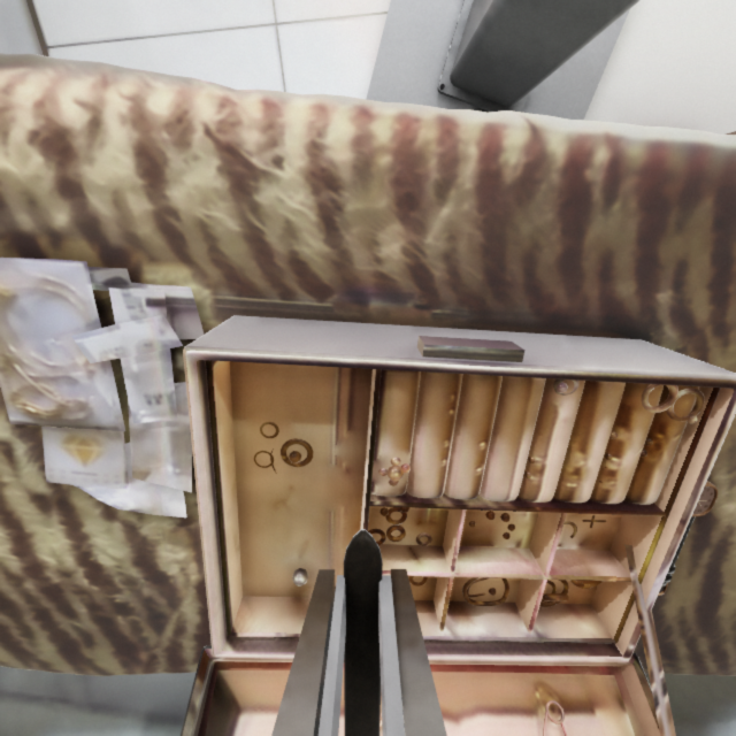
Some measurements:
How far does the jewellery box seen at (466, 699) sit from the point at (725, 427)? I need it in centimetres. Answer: approx. 16.0 centimetres
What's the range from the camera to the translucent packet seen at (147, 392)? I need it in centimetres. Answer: approx. 17.9 centimetres
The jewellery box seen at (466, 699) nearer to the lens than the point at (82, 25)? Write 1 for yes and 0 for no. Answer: 1
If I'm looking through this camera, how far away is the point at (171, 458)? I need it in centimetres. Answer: approx. 19.2 centimetres
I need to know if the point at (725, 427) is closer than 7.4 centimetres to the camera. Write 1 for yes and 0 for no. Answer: 0
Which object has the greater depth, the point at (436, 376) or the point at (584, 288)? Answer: the point at (584, 288)
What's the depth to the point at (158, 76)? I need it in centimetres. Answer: approx. 14.5 centimetres
